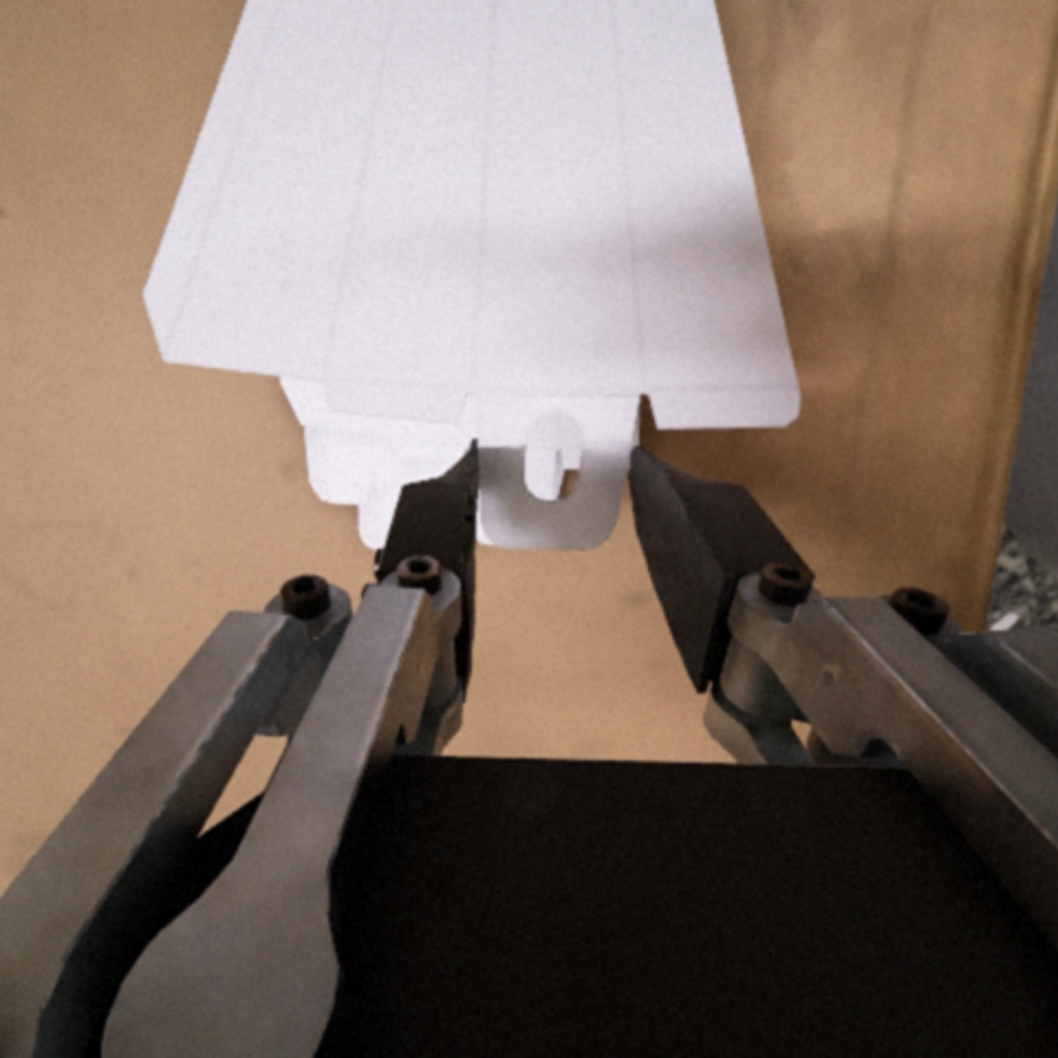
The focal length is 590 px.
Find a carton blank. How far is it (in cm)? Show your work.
Location: (340, 157)
Opposite edges: (149, 275), (773, 275)
Span in the image = 773 − 149 = 624 px
True span ≈ 13.5 cm
Depth = focal length × true span / span in the image = 590 × 13.5 / 624 = 12.8 cm
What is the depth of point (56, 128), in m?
0.212
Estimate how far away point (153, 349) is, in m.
0.233
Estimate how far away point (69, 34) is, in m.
0.203
